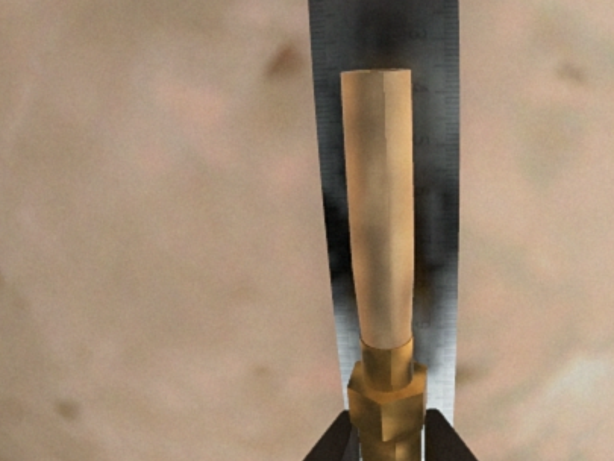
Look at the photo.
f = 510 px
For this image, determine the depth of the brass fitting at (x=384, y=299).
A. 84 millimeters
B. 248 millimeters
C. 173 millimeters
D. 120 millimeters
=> A
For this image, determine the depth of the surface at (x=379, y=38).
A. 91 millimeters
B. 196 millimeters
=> A
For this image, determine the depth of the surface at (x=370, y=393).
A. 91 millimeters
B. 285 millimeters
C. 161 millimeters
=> A
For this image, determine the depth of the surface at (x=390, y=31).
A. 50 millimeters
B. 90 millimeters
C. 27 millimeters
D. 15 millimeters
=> B
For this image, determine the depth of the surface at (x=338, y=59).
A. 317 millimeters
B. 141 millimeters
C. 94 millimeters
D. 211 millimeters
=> C
